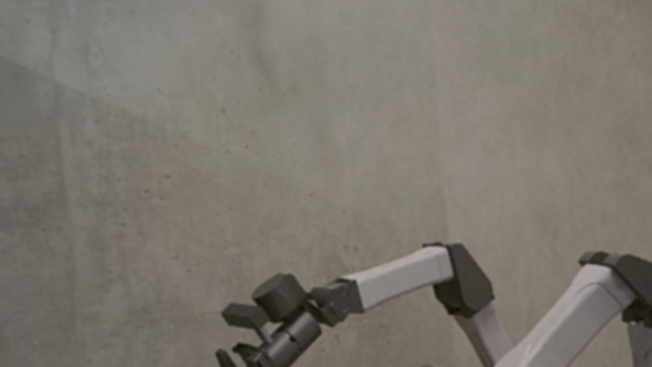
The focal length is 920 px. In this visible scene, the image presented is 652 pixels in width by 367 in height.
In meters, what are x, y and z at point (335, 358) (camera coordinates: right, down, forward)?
(0.023, 0.406, 2.119)

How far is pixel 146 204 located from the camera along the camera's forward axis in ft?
6.817

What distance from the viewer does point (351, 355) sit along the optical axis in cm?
212.4

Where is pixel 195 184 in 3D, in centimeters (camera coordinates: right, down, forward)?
(-29.6, 0.2, 209.3)

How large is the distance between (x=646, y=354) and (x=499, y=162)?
1.080m

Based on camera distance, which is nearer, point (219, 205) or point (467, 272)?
point (467, 272)

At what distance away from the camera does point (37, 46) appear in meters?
2.059

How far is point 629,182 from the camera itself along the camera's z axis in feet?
7.292

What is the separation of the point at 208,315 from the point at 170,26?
65.7 centimetres

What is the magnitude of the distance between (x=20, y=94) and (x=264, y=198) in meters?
0.582

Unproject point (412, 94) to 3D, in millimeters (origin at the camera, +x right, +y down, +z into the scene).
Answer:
(201, -207, 2163)

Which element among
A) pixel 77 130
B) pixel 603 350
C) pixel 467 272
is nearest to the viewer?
pixel 467 272

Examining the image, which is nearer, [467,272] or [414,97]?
[467,272]

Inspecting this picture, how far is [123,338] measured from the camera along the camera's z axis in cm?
206.0

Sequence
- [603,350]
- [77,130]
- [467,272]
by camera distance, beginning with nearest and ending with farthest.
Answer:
[467,272]
[77,130]
[603,350]

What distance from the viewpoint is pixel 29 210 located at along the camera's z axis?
2046 mm

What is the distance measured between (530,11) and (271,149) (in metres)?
0.694

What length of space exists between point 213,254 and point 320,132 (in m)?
0.372

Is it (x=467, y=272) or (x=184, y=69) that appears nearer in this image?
(x=467, y=272)

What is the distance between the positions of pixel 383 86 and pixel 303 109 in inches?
7.61

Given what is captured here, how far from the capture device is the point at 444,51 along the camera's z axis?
85.66 inches

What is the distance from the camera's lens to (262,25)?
2123 mm

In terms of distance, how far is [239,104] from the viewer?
6.929 ft
